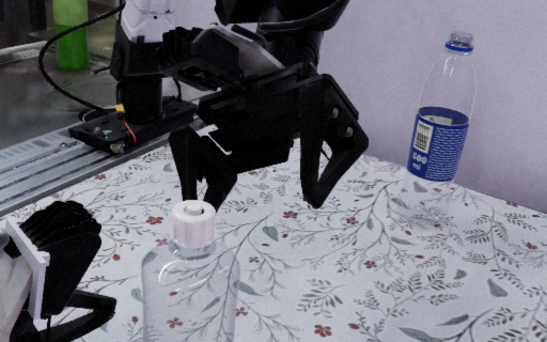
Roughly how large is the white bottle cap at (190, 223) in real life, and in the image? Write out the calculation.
True size ~ 2.7 cm
Endpoints: (170, 223), (215, 223)
Size in pixels = 215 - 170 = 45 px
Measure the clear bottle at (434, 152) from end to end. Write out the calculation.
True size ~ 23.2 cm
Endpoints: (417, 225), (463, 32)
Size in pixels = sqrt((463 - 417)**2 + (225 - 32)**2) = 198 px
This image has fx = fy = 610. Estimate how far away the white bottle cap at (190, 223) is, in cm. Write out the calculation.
Depth = focal length * true size / size in pixels = 610 * 2.7 / 45 = 36.6 cm
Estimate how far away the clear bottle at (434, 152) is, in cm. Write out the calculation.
Depth = focal length * true size / size in pixels = 610 * 23.2 / 198 = 71.5 cm
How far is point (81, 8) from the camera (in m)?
1.11
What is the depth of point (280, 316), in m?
0.57
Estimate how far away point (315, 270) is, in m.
0.65
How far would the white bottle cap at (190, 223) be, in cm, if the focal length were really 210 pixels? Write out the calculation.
Depth = focal length * true size / size in pixels = 210 * 2.7 / 45 = 12.6 cm
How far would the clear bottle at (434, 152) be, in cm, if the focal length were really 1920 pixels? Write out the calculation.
Depth = focal length * true size / size in pixels = 1920 * 23.2 / 198 = 225.0 cm
